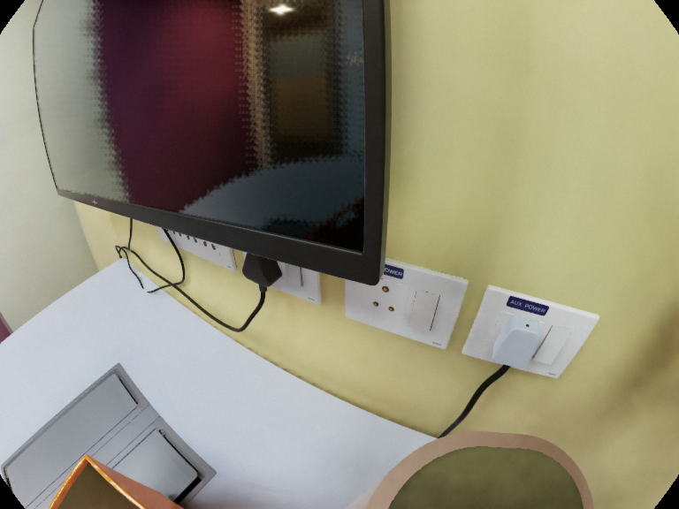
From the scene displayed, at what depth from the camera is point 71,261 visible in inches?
43.69

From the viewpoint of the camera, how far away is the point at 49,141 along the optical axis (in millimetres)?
367

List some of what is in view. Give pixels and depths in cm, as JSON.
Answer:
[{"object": "white wall switch plate", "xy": [422, 315], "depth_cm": 25.0}]

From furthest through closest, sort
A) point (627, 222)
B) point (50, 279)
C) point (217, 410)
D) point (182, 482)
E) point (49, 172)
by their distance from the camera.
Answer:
point (50, 279), point (49, 172), point (217, 410), point (182, 482), point (627, 222)

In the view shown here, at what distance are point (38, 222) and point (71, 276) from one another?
0.395 m

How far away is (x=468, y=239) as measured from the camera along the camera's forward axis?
0.686 ft

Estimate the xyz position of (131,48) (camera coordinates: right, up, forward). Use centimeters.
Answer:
(-17.4, 17.3, 14.0)

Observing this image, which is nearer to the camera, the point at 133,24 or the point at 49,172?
the point at 133,24

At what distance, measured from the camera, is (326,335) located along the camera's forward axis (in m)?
0.357

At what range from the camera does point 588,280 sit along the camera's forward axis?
0.542ft

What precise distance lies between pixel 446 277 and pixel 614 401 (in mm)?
287

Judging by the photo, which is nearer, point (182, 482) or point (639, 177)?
point (639, 177)

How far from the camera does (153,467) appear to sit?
247mm

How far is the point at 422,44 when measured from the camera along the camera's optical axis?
154 millimetres

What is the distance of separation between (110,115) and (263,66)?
0.716 feet

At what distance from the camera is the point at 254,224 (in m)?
0.176

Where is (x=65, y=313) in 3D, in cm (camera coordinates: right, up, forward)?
(-75.2, -16.2, 49.0)

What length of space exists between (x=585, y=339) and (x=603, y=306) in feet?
0.115
